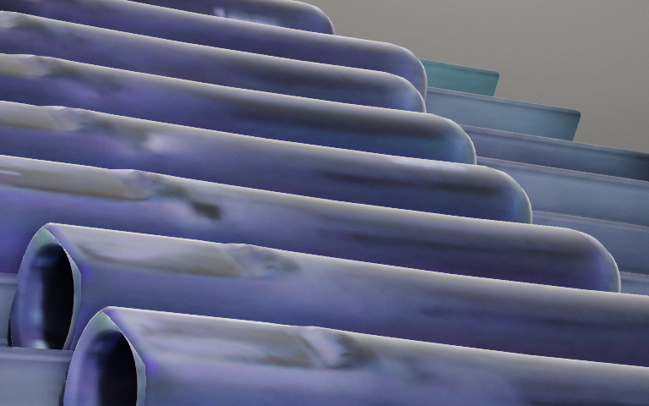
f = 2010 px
Operator: Estimate depth: the spot at (403, 302). Measure in cm.
Robot: Approx. 42.9 centimeters.
Operator: I'm wondering how far the spot at (403, 302) is from the spot at (173, 150). Measure in cm.
Robot: Approx. 7.9 centimeters.
Operator: The spot at (76, 33) — depth (cm)?
Robot: Approx. 54.7 centimeters.
Operator: For this image, determine the depth of the spot at (24, 336). Measure in cm.
Robot: Approx. 40.7 centimeters.
Operator: Tell me which of the spot at (173, 150) and the spot at (531, 129) sits nearer to the lens.
Robot: The spot at (173, 150).
Operator: In terms of depth, which comes first from the camera: the spot at (291, 4) or the spot at (155, 76)?
Robot: The spot at (155, 76).
Operator: Checking: how far is the spot at (76, 33) from the spot at (155, 76) (cm)?
Robot: Approx. 3.3 centimeters.
